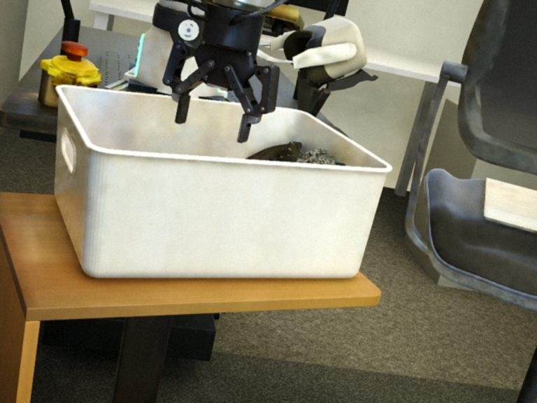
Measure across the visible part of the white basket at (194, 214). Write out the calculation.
Physical size ~ 41.0 cm
Edge pixels: (54, 178), (375, 211)
Size in pixels = sqrt((375 - 54)**2 + (211 - 178)**2) = 323 px
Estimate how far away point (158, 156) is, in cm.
81.5
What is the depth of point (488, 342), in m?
2.606
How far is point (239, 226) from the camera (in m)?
0.894
